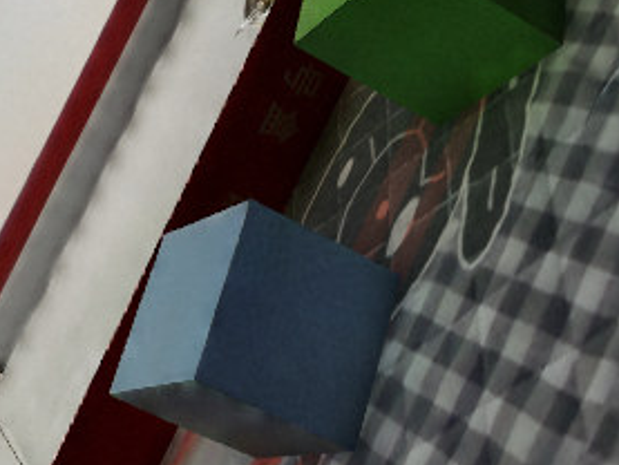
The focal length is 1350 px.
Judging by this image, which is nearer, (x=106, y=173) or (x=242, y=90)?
(x=242, y=90)

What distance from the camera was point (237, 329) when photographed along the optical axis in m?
0.40

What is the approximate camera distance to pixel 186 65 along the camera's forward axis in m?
0.70

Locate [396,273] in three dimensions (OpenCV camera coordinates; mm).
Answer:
(28, 13, 433)

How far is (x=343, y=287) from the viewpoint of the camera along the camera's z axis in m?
0.42

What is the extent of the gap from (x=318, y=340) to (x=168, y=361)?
1.81 inches

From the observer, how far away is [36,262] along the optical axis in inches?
29.25

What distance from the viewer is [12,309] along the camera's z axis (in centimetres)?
74.2

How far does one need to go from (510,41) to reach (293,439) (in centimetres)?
13.9

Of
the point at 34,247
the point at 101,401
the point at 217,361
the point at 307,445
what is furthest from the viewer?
the point at 34,247

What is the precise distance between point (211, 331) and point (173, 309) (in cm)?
3.3

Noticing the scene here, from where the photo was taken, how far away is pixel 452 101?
0.44 meters

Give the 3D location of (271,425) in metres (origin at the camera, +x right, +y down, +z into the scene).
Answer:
(-0.012, 0.059, 0.411)

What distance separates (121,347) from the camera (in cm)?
51.0

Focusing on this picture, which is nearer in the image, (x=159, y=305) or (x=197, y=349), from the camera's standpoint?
(x=197, y=349)

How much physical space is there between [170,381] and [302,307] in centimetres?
4.6

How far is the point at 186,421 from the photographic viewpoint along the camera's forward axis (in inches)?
17.30

